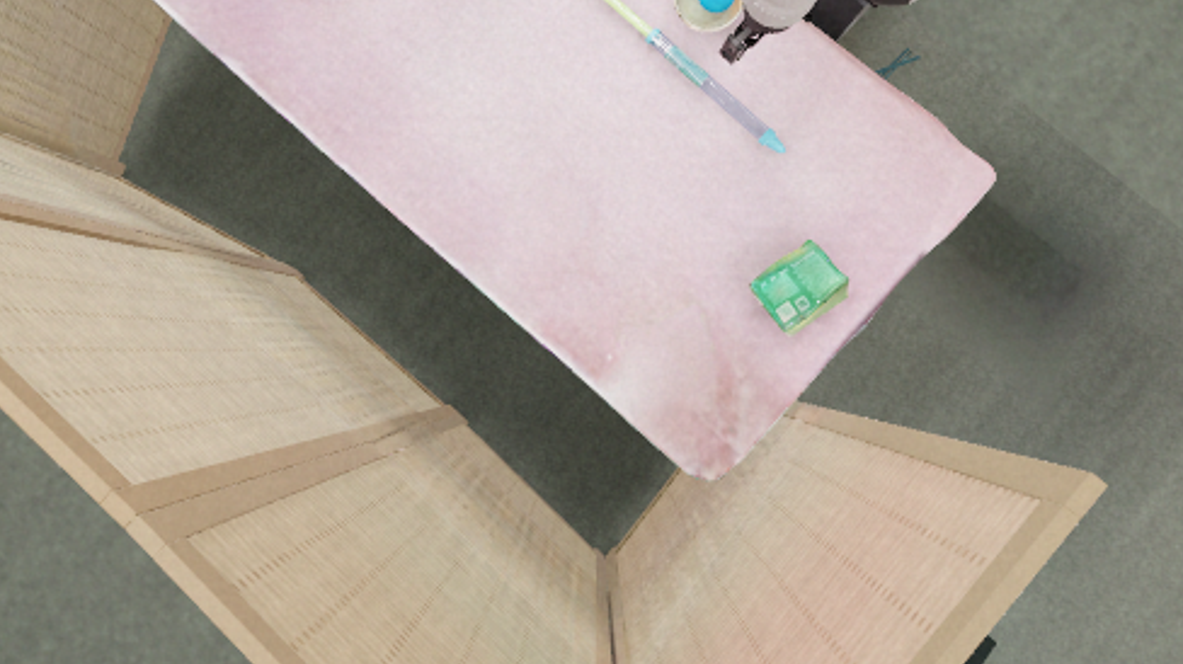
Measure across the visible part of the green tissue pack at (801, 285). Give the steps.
True size ~ 13.4 cm
Edge pixels: (766, 312), (833, 263)
Size in pixels = sqrt((833 - 766)**2 + (312 - 263)**2) = 83 px
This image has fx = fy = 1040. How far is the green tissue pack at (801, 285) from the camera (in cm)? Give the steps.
Distance = focal length * true size / size in pixels = 1040 * 13.4 / 83 = 167.9 cm
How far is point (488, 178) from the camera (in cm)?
178.4
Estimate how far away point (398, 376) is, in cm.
231.5
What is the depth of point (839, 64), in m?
1.77
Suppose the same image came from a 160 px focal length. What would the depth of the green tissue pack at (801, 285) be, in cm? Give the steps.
Distance = focal length * true size / size in pixels = 160 * 13.4 / 83 = 25.8 cm
